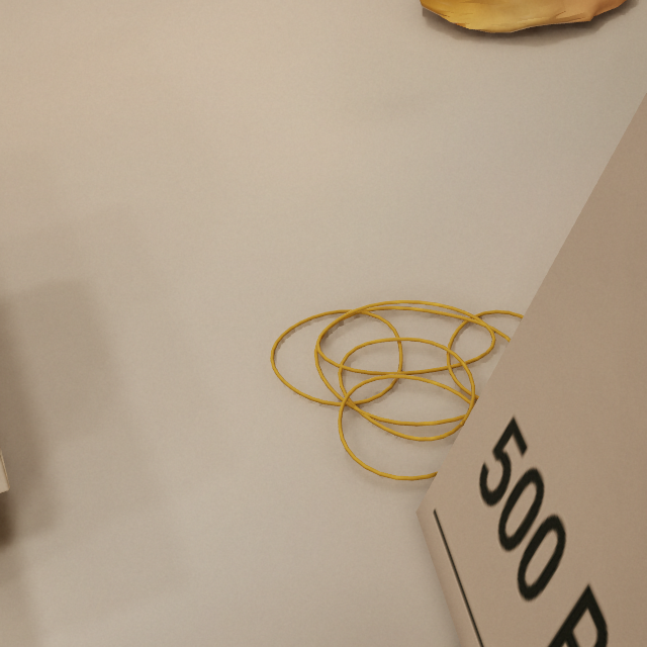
Question: Does the spot at pixel x=246, y=461 appear deeper in the image than the spot at pixel x=546, y=299?
Answer: Yes

Question: How far back from the lens is the spot at pixel x=147, y=535? Spell it out.
Answer: Eighteen inches

Question: What depth would a depth sensor at the camera report for the spot at pixel x=130, y=280? Spell it out.
Answer: Twenty-three inches

Question: Is the spot at pixel x=568, y=264 nearer to the point the photo was taken from than the spot at pixel x=502, y=194?
Answer: Yes

